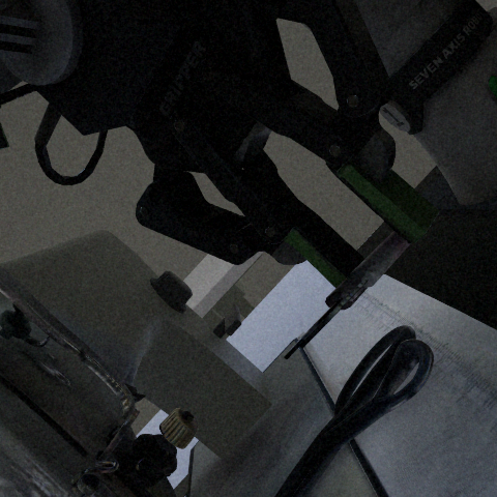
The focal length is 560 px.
depth reading for the black scissors = 40 centimeters.
the black knob at (x=177, y=301) distance to camera = 57 centimeters.
viewer distance to the ridged knob at (x=171, y=430) = 26 centimeters.
